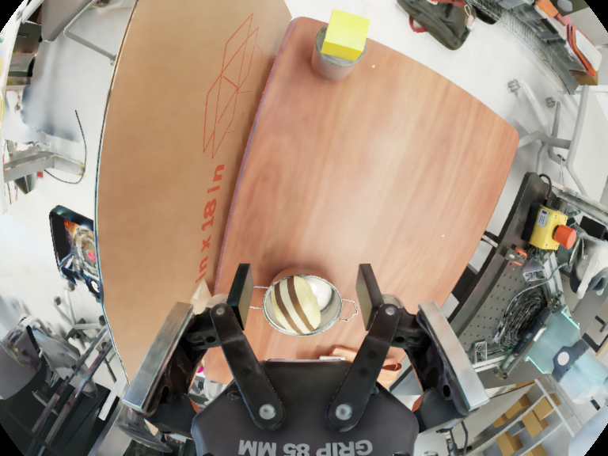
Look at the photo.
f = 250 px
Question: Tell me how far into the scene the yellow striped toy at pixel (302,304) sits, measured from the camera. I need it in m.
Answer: Depth: 0.243 m.

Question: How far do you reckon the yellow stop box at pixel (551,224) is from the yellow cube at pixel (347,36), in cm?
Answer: Around 45.3 cm.

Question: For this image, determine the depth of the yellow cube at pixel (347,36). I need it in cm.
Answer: I'd estimate 13.9 cm.

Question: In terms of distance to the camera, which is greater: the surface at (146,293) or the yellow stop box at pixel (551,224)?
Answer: The more distant is the yellow stop box at pixel (551,224).

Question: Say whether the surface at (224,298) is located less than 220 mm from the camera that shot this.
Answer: yes

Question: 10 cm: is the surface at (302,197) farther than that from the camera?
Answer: yes

